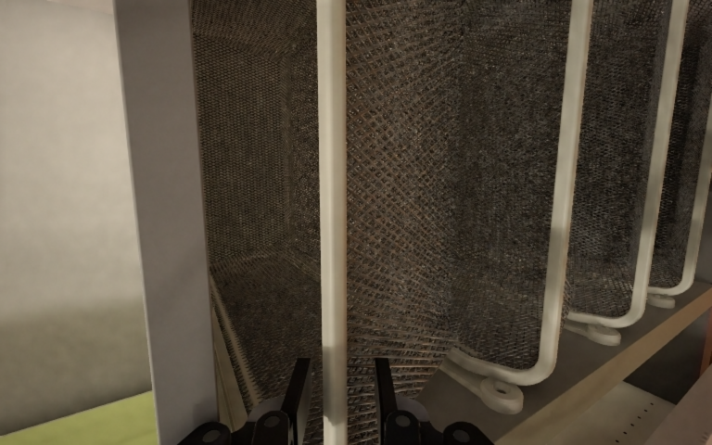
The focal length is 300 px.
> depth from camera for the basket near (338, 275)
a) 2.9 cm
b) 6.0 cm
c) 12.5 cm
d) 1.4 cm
c)
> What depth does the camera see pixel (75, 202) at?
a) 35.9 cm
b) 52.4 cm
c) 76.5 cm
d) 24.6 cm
b)
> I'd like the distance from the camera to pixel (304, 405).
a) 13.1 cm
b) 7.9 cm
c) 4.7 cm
a)
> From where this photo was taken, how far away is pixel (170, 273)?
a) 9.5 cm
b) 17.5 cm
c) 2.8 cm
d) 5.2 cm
a)
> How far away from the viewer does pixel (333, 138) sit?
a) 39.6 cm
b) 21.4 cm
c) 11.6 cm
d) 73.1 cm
c)
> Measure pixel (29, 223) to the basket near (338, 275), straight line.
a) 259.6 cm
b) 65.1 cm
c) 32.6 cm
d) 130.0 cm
b)
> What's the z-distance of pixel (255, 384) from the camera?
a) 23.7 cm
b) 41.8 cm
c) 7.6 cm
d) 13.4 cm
a)
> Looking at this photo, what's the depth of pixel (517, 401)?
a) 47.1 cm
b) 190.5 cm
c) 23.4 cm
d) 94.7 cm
c)
